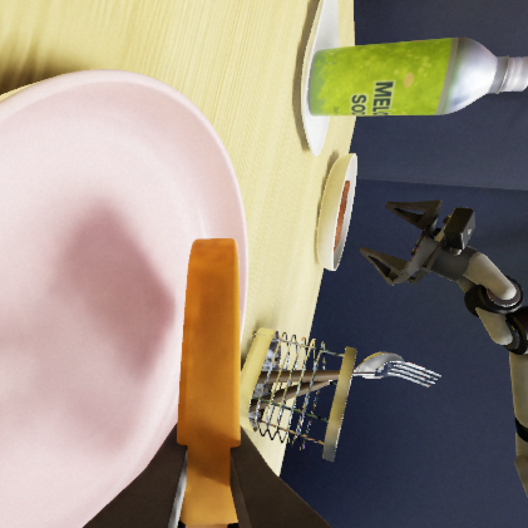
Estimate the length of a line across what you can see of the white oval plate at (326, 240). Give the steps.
True span ≈ 18.7 cm
Opposite edges: (326, 268), (345, 154)
Span in pixels = √((345 − 326)² + (268 − 154)²) = 116 px
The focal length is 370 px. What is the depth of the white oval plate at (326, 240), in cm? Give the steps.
Depth = focal length × true span ÷ span in pixels = 370 × 18.7 ÷ 116 = 59.6 cm
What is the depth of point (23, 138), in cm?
10.5
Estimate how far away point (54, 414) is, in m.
0.141
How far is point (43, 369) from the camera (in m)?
0.131
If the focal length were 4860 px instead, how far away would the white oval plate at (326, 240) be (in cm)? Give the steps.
Depth = focal length × true span ÷ span in pixels = 4860 × 18.7 ÷ 116 = 783.5 cm
